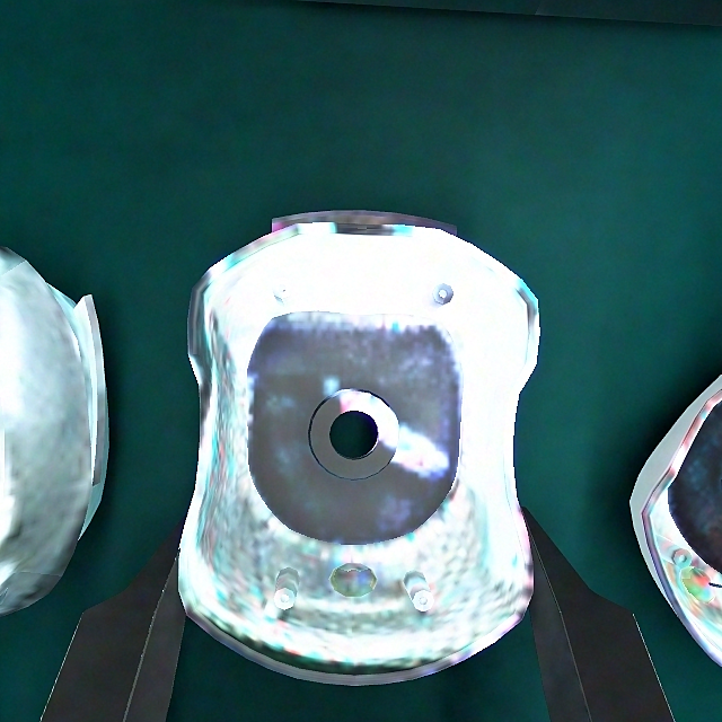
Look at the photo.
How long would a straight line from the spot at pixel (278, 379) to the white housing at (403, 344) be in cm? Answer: 3.1 cm
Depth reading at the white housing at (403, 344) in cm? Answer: 17.6 cm
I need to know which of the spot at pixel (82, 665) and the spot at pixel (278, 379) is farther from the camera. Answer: The spot at pixel (278, 379)
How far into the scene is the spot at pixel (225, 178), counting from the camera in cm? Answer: 20.1 cm
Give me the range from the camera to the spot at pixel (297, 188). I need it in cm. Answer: 20.1 cm
